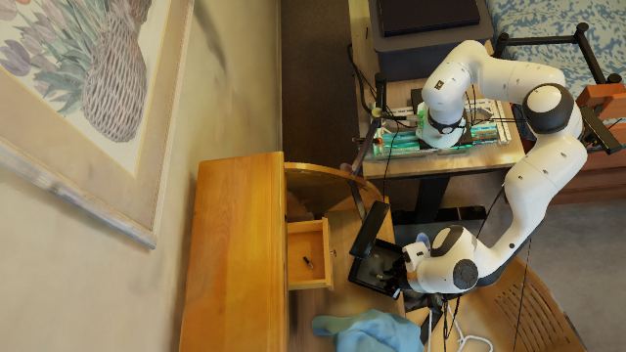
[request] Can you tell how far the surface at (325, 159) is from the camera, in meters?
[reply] 2.442 meters
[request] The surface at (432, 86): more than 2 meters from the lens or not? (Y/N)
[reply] N
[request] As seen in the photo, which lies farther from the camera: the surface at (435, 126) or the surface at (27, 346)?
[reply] The surface at (435, 126)
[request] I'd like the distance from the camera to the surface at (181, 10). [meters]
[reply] 1.179 meters
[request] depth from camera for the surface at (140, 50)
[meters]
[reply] 0.920 meters
